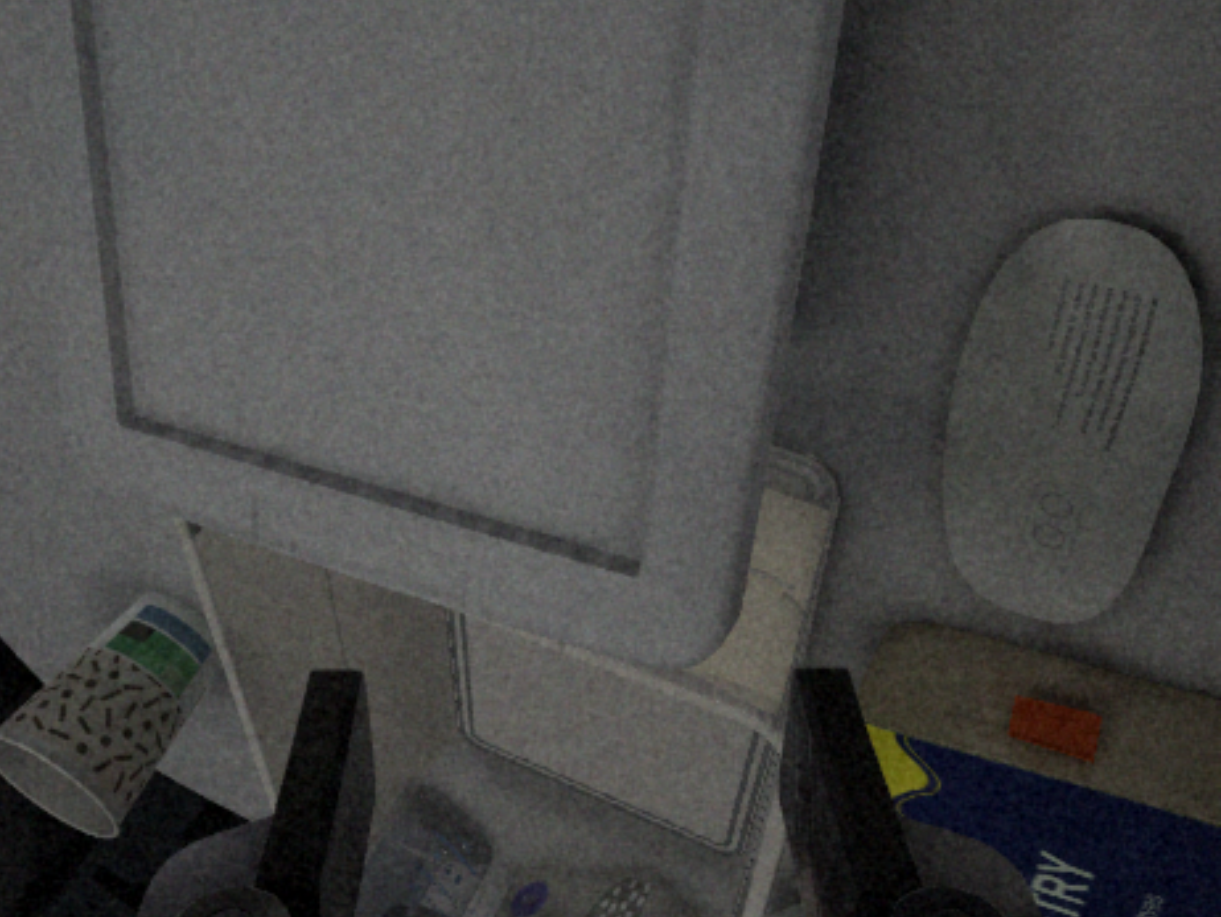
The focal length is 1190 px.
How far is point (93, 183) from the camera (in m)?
0.306
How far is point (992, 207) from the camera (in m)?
0.304
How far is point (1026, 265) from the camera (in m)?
0.306
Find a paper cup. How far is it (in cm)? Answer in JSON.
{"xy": [88, 746], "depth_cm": 61.1}
